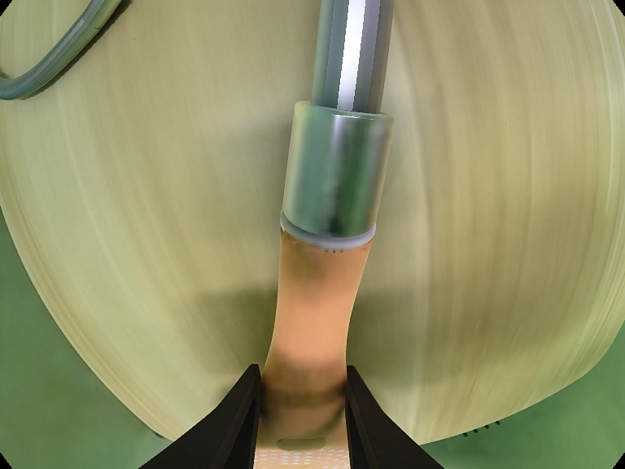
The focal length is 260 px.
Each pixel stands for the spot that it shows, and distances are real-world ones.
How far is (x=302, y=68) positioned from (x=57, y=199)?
0.542ft

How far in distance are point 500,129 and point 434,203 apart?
46 mm

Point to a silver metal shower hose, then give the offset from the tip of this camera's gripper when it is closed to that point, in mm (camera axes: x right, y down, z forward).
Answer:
(341,74), offset (10, -90, -64)

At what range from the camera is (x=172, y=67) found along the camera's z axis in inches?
3.27

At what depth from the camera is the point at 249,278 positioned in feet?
0.398

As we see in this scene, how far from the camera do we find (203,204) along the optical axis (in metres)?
0.107

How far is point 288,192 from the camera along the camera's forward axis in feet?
0.183

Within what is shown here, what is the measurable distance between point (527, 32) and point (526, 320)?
0.552 feet

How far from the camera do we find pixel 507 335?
0.435 feet

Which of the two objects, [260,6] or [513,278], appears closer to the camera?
[260,6]

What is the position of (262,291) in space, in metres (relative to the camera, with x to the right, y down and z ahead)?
(-0.024, 0.028, 0.124)

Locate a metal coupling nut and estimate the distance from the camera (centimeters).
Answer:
(320, 168), 4.8 centimeters

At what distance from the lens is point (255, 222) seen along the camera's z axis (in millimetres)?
110

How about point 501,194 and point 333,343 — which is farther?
point 501,194

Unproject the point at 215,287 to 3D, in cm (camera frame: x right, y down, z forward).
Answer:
(-4.9, 2.7, 12.5)

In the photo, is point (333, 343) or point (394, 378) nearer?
point (333, 343)

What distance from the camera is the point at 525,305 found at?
0.123m

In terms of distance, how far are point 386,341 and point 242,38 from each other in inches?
6.34

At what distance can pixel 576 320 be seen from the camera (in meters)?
0.129
